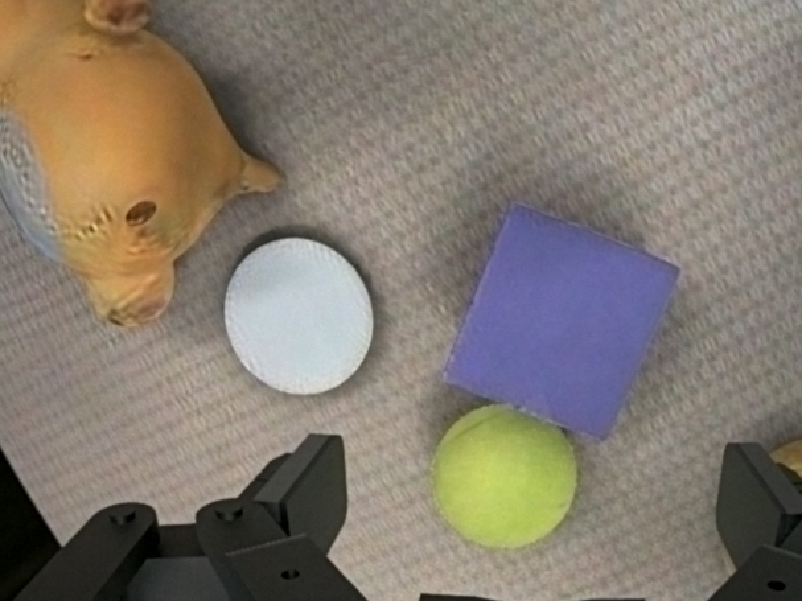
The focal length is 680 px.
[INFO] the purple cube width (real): 6.8 cm
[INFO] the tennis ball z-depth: 27.2 cm
